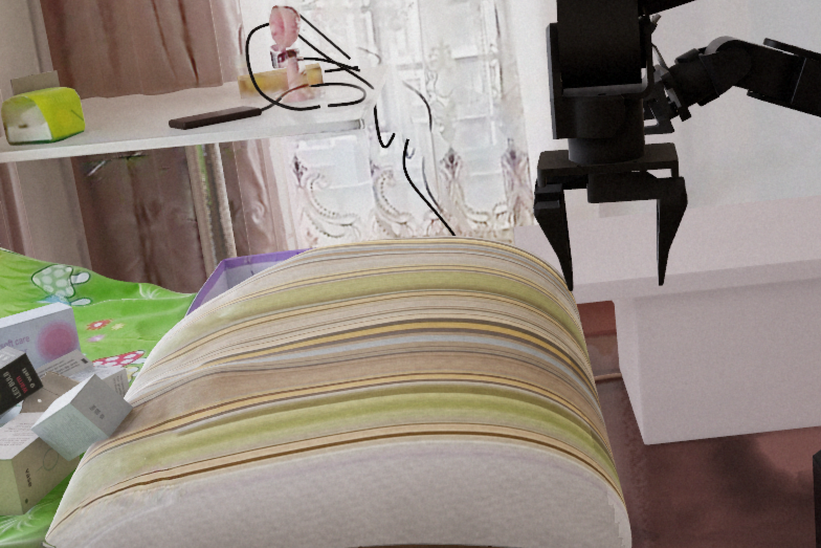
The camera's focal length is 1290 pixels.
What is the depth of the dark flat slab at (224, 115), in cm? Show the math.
Physical span ≈ 16.5 cm
Edge pixels: (169, 126), (260, 109)
Span in pixels = √((260 - 169)² + (126 - 109)²) = 93 px
Distance = focal length × physical span / span in pixels = 1290 × 16.5 / 93 = 228.9 cm
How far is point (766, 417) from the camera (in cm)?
249.8
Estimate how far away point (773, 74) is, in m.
1.643
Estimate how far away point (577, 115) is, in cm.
91.8
